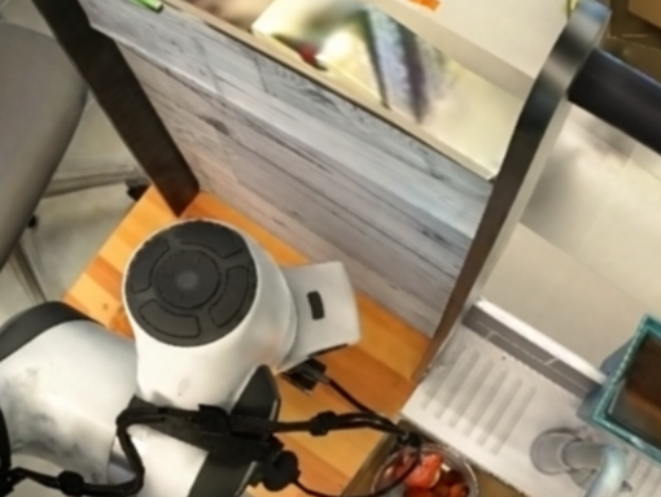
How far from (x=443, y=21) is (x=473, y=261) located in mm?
1350

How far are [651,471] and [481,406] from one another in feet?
0.696

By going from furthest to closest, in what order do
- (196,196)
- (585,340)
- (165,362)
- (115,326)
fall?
(585,340), (196,196), (115,326), (165,362)

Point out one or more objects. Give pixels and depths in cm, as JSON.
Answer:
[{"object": "teal planter box", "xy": [637, 405], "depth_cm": 47.7}, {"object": "reddish-brown toy", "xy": [454, 489], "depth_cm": 63.0}]

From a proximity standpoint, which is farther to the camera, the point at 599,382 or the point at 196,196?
the point at 196,196

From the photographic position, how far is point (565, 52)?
151mm

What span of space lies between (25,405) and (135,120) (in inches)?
12.21

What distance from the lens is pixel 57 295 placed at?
1311 mm

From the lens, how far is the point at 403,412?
622 mm

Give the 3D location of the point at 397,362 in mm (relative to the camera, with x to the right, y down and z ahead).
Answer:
(71, 123, 639)

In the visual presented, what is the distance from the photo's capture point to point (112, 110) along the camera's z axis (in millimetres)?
498

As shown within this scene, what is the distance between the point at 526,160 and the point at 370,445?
0.495m

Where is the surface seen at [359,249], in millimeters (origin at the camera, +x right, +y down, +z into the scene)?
(25, 1, 520)

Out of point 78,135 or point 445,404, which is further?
point 78,135

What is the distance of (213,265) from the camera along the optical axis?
0.980 ft

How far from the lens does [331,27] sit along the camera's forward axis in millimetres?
206

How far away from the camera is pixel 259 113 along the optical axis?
365 mm

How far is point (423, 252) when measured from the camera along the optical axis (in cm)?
42.3
